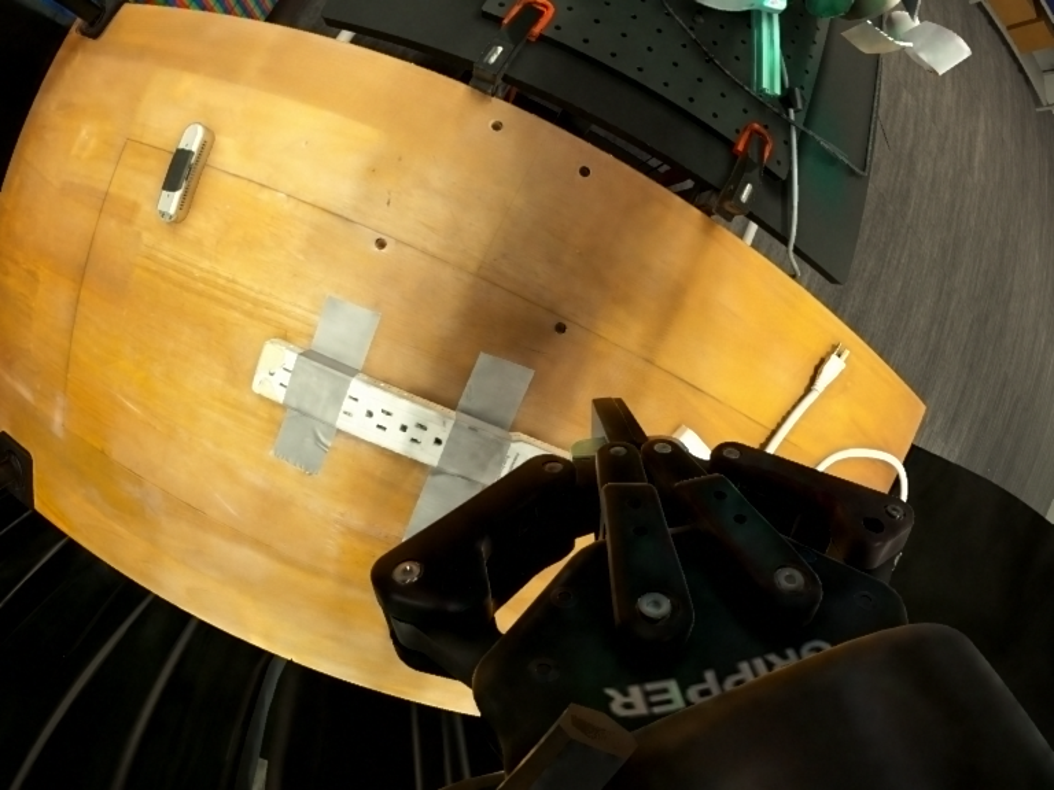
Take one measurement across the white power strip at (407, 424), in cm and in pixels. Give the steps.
Real size ≈ 8.3 cm
Edges: (345, 399), (445, 440)
Size in the image = sqrt((445 - 345)^2 + (440 - 399)^2) = 108 px
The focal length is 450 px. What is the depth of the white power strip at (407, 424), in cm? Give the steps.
Distance = focal length * real size / size in the image = 450 * 8.3 / 108 = 34.6 cm
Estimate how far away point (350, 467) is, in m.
0.364
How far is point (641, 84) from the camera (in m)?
0.306
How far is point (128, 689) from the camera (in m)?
0.271
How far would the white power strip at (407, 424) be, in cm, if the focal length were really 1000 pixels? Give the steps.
Distance = focal length * real size / size in the image = 1000 * 8.3 / 108 = 76.9 cm
